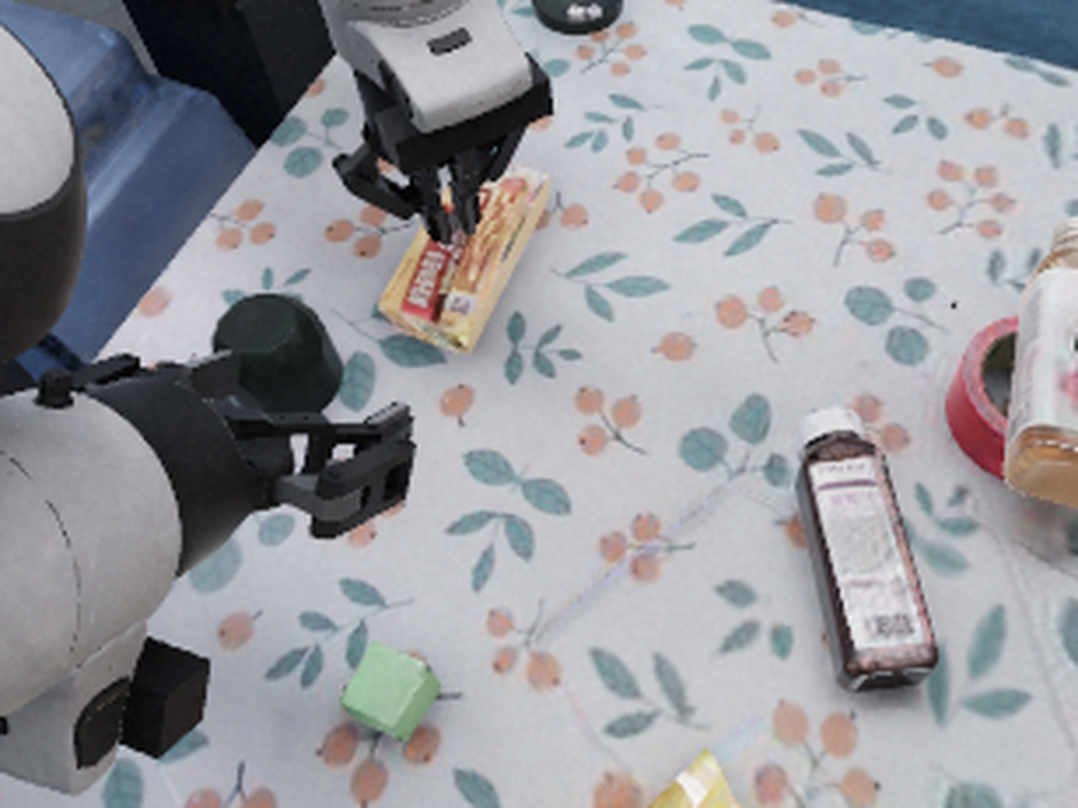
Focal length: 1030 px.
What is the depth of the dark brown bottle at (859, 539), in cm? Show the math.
Real size ≈ 14.8 cm
Opposite edges: (836, 430), (891, 689)
Size in the image = √((891 − 836)² + (689 − 430)²) = 265 px
Distance from the camera = focal length × real size / size in the image = 1030 × 14.8 / 265 = 57.5 cm
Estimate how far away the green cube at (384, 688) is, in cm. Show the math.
Real size ≈ 4.7 cm
Opposite edges: (354, 671), (426, 711)
Size in the image = √((426 − 354)² + (711 − 671)²) = 82 px
Distance from the camera = focal length × real size / size in the image = 1030 × 4.7 / 82 = 59.0 cm
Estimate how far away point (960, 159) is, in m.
0.806
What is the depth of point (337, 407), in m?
0.694
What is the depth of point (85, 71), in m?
0.855
